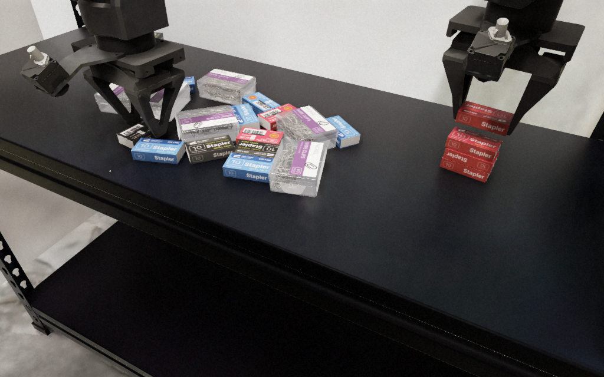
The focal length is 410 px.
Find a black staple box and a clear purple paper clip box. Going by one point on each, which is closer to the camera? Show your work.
Black staple box: pixel (207, 146), depth ~ 46.1 cm
Clear purple paper clip box: pixel (239, 83), depth ~ 56.3 cm
Compare the depths: 46.1 < 56.3
Closer to the camera: black staple box
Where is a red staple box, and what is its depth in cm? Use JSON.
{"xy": [504, 118], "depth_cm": 41.1}
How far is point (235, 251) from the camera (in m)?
0.401
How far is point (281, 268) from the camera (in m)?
0.382
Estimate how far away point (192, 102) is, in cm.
57.0
